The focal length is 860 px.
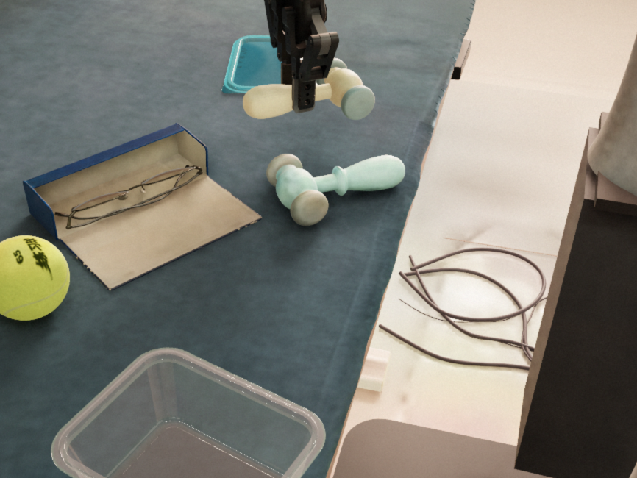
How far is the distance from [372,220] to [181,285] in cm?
18.9

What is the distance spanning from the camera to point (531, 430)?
103.8 centimetres

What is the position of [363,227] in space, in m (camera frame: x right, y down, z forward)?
(0.040, -0.010, 0.783)

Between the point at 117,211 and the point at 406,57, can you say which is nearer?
the point at 117,211

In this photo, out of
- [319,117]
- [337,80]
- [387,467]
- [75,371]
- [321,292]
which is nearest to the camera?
[75,371]

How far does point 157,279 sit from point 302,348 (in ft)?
0.477

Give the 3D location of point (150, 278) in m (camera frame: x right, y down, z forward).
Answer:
(-0.141, 0.033, 0.722)

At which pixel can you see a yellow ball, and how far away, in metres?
(34,268), 0.646 metres

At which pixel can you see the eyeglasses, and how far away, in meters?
(90, 203), 0.763 meters

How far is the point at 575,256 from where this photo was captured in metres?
0.871

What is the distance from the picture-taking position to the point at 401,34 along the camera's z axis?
1104 mm

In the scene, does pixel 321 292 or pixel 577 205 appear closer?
pixel 321 292

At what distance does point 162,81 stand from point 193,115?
0.089m

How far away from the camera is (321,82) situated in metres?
0.887

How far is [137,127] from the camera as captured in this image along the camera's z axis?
0.913 m

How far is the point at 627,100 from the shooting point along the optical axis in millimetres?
802

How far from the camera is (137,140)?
823 mm

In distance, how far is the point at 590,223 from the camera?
0.843 m

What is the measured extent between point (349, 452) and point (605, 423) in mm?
419

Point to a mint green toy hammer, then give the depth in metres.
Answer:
[354, 177], 0.804 metres

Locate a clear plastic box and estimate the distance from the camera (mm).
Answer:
(153, 470), 566 mm
